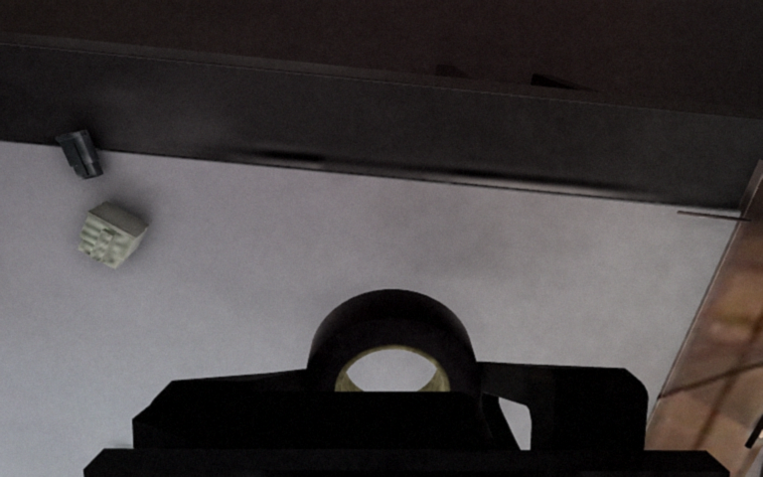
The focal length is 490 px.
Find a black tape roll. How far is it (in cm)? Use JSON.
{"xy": [379, 318], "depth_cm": 15.8}
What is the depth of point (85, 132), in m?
0.193
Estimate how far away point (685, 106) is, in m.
0.207
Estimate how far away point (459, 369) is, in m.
0.165
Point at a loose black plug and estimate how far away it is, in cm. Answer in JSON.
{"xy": [86, 159], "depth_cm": 19.3}
